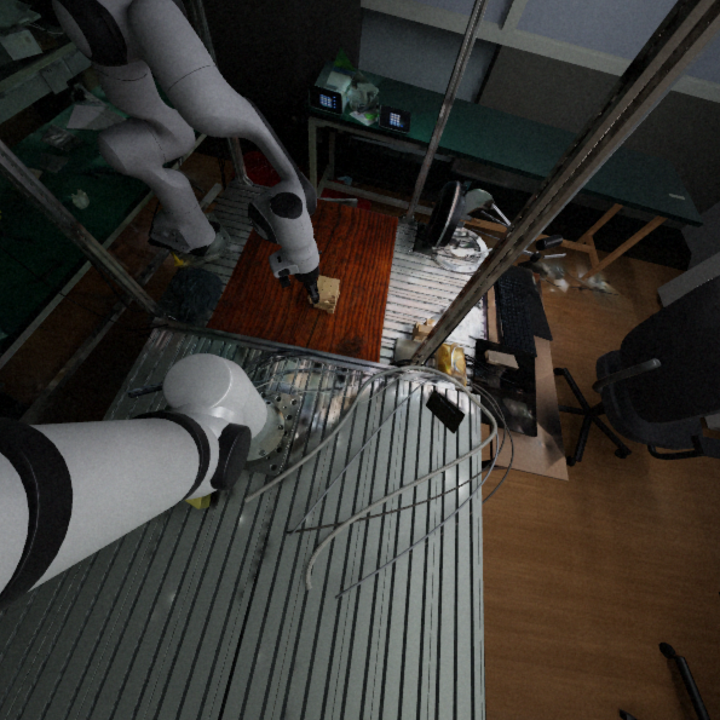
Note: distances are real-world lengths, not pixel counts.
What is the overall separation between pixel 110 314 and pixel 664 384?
264.9cm

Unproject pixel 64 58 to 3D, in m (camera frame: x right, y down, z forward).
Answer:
(-1.317, -1.349, 1.242)

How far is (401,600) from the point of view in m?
0.683

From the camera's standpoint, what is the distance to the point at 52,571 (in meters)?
0.183

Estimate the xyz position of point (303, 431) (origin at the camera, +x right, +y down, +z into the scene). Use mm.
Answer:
(-162, 200, 810)

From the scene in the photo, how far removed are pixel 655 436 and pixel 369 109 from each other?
2294 mm

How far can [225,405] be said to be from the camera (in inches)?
17.90

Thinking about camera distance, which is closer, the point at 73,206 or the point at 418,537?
the point at 418,537

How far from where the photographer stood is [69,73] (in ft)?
4.178

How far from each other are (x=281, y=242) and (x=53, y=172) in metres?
1.331

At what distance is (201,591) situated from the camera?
0.644m

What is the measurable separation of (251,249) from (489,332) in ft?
3.352

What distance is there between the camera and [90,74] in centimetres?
141.4

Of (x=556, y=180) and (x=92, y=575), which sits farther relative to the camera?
(x=92, y=575)

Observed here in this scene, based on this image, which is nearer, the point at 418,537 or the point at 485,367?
the point at 418,537

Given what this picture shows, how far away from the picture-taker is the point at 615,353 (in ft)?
4.890

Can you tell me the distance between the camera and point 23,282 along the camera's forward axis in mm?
971

